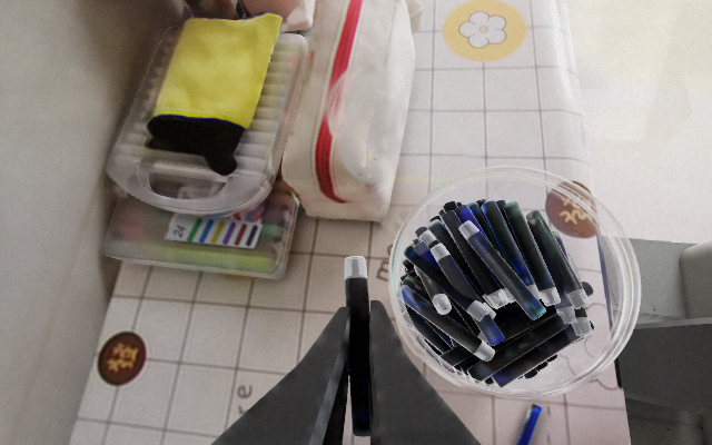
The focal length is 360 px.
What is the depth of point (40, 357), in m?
0.262
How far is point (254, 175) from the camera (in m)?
0.288
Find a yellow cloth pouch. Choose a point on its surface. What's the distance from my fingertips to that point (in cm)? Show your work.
Where the fingertips would meet: pixel (360, 318), depth ~ 11.2 cm
Yellow cloth pouch: pixel (206, 56), depth ~ 30.5 cm
Forward = object depth - fingertip depth = 30.5 - 11.2 = 19.3 cm
Right of the fingertips ~ -12.7 cm
Down from the fingertips ~ -17.0 cm
Distance = sqrt(forward**2 + right**2 + down**2) = sqrt(19.3**2 + (-12.7)**2 + (-17.0)**2) = 28.7 cm
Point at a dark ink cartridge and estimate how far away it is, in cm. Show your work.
Location: (485, 245)
Opposite edges: (462, 224), (540, 316)
Apparent size = sqrt((540 - 462)**2 + (316 - 224)**2) = 121 px
Physical size ~ 5.1 cm
Depth = focal length * physical size / apparent size = 360 * 5.1 / 121 = 15.2 cm
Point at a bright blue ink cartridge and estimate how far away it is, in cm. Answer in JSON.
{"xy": [527, 425], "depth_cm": 24.7}
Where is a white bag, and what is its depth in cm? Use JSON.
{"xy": [349, 89], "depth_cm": 25.7}
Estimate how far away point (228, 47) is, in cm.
30.7
